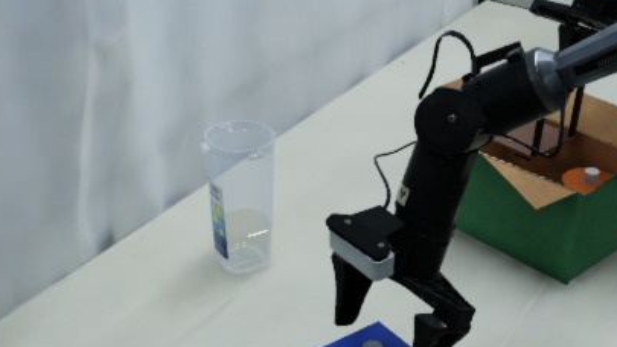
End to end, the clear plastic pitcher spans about 7 inches.
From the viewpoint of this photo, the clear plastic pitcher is 44 inches away.
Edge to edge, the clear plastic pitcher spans 3 inches.
